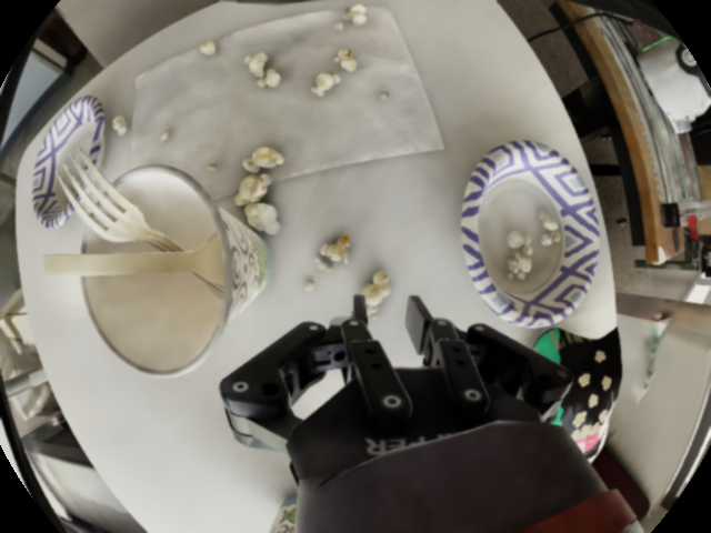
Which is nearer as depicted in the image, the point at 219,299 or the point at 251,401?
the point at 251,401

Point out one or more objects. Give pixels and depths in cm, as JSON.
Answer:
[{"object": "spoon", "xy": [199, 258], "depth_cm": 15.0}, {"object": "beige fork", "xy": [133, 230], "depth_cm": 10.1}, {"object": "popcorn", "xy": [376, 297], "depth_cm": 19.0}]

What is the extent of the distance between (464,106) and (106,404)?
0.496 metres

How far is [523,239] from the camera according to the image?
193 millimetres

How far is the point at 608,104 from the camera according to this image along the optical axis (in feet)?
0.916

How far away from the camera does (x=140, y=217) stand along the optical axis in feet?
0.322

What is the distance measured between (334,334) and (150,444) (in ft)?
0.947

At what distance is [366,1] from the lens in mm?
194

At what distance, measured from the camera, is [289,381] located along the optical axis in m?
0.101

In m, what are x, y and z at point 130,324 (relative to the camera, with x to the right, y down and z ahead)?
(-0.115, 0.030, 0.105)

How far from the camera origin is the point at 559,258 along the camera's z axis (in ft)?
0.682

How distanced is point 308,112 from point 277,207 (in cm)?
8.2

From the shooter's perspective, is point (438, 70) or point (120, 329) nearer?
point (120, 329)

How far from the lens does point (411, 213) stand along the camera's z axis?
8.05 inches

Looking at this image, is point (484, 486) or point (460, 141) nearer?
point (484, 486)

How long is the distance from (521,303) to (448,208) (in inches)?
3.82

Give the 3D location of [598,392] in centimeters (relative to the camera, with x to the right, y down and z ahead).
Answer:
(22.9, 11.9, 16.7)

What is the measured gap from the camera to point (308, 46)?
0.191 meters
